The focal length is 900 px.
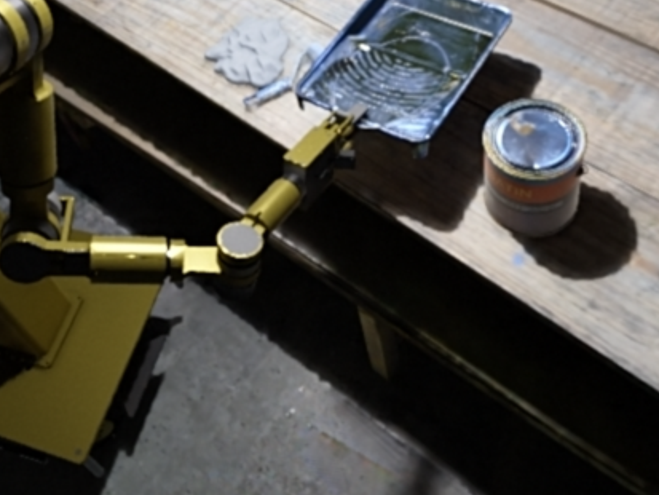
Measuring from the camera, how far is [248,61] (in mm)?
1752

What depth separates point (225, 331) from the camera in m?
2.288

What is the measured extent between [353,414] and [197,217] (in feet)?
2.303

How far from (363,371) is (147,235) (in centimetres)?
71.6

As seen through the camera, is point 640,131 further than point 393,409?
No

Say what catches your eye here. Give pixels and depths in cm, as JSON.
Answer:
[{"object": "grey cloth rag", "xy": [257, 56], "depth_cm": 175.3}, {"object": "paint roller tray", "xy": [412, 61], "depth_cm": 156.0}]

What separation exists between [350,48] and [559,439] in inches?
30.22

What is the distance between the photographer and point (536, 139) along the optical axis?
1.410 metres

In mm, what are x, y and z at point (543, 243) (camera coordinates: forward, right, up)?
(1512, 343, 11)

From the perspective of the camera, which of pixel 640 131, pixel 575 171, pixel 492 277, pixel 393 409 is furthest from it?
pixel 393 409

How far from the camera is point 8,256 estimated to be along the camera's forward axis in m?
1.217

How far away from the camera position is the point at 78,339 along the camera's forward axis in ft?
6.584

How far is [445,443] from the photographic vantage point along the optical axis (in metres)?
2.079

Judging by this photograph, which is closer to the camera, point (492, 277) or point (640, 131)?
point (492, 277)

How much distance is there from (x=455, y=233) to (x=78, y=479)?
114.6 cm

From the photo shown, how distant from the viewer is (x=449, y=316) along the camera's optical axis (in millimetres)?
1786

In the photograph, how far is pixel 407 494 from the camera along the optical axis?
6.679 feet

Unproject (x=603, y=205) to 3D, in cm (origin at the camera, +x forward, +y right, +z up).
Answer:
(153.2, 44.6, 7.4)
